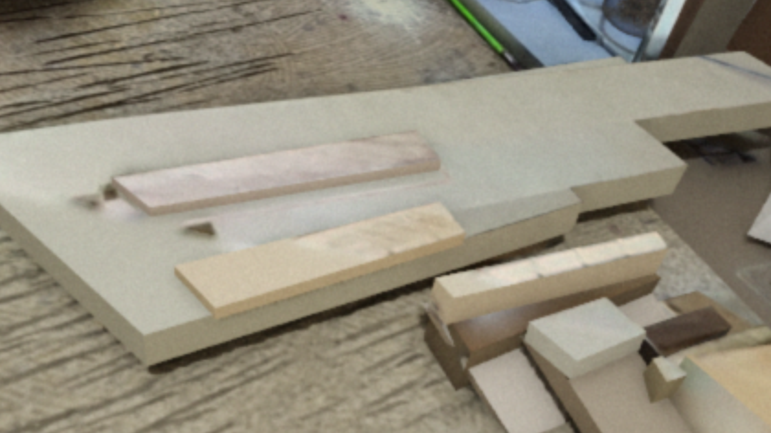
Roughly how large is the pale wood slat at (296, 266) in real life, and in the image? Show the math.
True size ≈ 16.1 cm
Endpoints: (191, 293), (460, 226)
Size in the image = √((460 - 191)² + (293 - 226)²) = 277 px
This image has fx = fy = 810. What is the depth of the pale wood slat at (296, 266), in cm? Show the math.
Depth = focal length · true size / size in the image = 810 · 16.1 / 277 = 47.1 cm
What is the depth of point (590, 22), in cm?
81.7
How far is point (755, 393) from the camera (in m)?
0.440
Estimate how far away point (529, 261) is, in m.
0.476
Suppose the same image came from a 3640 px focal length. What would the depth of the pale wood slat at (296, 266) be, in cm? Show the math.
Depth = focal length · true size / size in the image = 3640 · 16.1 / 277 = 211.6 cm
